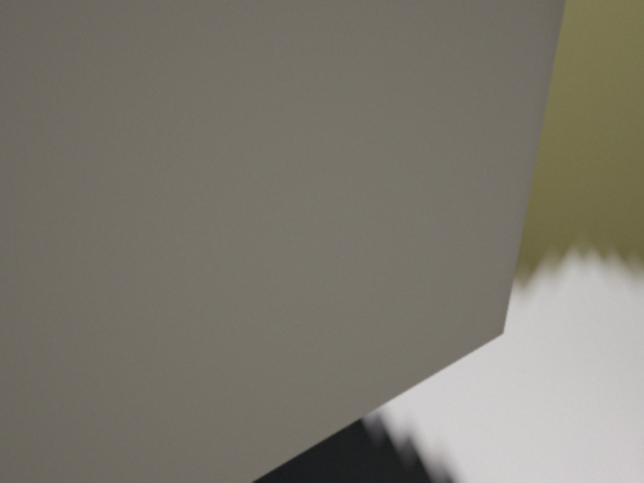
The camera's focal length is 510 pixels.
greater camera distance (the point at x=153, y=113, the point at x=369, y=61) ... point at x=369, y=61
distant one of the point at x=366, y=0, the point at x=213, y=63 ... point at x=366, y=0
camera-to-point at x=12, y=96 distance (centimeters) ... 125
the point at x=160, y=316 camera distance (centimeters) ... 171
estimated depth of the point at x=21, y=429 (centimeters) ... 152
